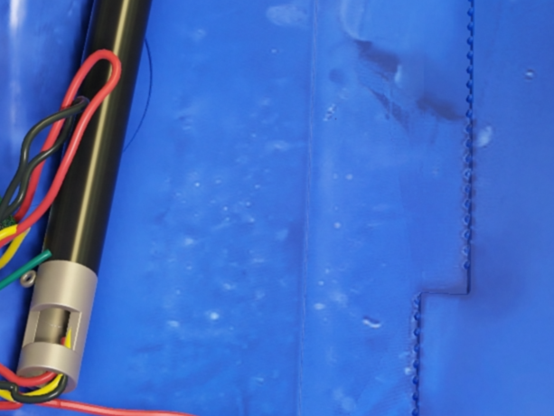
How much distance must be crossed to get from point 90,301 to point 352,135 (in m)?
0.057

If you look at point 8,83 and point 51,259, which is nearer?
point 51,259

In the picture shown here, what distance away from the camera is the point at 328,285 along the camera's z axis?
1.613 ft

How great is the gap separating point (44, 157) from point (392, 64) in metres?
0.065

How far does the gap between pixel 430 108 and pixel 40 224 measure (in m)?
0.067

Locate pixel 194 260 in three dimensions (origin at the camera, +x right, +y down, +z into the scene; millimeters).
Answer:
(-13, 8, 492)

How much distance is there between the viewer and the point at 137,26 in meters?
0.498

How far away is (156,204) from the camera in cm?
49.6

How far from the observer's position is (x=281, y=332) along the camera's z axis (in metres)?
0.486

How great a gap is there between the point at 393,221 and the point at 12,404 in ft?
0.229

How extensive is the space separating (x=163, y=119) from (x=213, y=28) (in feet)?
0.063

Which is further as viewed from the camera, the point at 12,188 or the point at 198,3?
the point at 198,3

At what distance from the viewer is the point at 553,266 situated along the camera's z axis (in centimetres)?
49.3

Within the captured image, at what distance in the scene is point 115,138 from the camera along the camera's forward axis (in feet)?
1.600

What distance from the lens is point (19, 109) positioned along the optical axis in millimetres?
505

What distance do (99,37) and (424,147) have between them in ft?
0.184

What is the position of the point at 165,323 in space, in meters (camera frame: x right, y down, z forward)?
(-0.018, 0.018, 0.486)

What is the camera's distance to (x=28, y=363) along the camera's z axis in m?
0.467

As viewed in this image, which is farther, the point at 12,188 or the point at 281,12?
the point at 281,12

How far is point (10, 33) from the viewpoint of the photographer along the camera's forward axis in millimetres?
512

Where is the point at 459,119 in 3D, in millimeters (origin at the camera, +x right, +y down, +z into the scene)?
(30, -14, 506)
